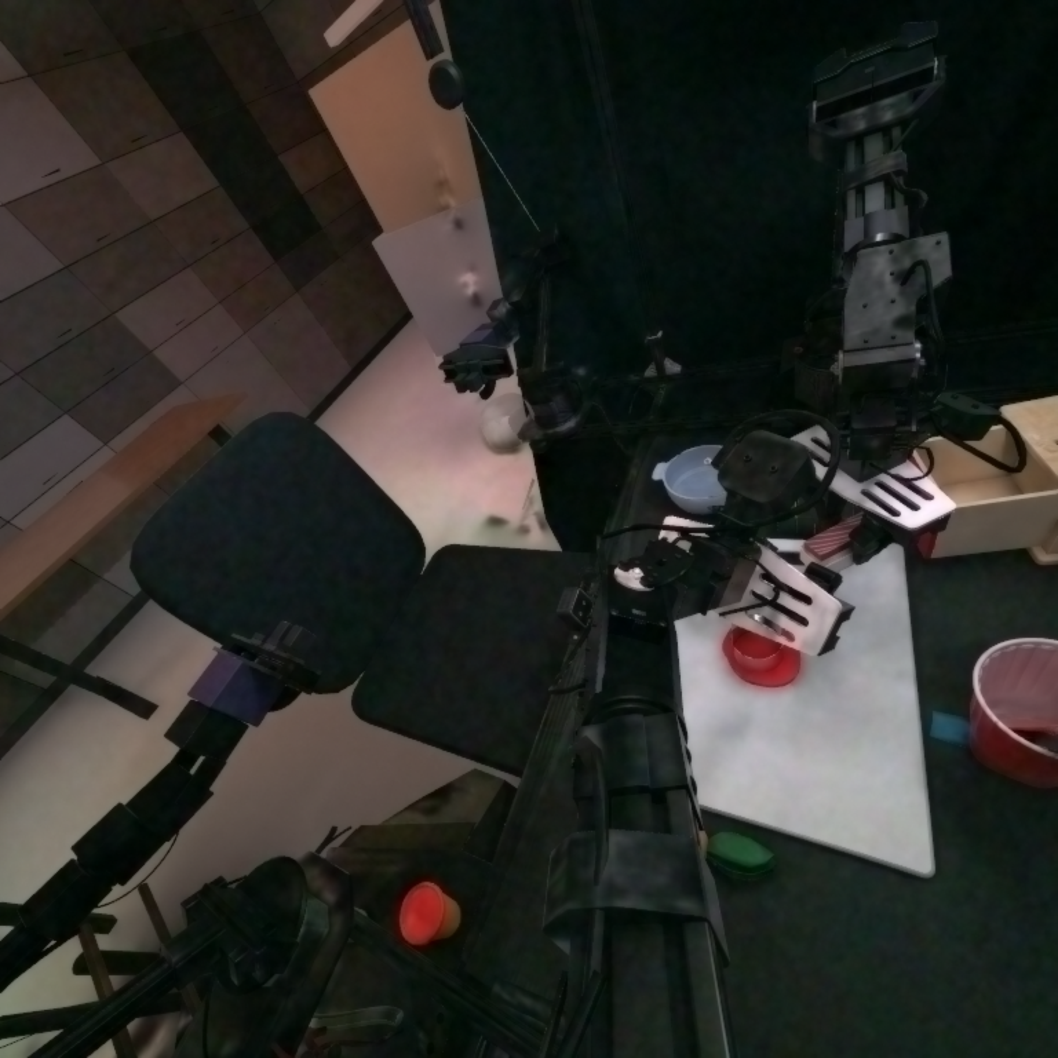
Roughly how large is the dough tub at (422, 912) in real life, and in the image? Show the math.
Actual span ~ 8.3 cm
Opposite edges: (401, 913), (461, 913)
Apparent span = 461 - 401 = 60 px
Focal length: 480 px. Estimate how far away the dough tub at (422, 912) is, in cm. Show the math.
Distance = focal length * actual span / apparent span = 480 * 8.3 / 60 = 66.4 cm
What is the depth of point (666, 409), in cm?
96.7
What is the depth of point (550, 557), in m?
1.013
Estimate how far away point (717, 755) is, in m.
0.521
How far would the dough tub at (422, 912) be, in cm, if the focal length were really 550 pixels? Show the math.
Distance = focal length * actual span / apparent span = 550 * 8.3 / 60 = 76.1 cm
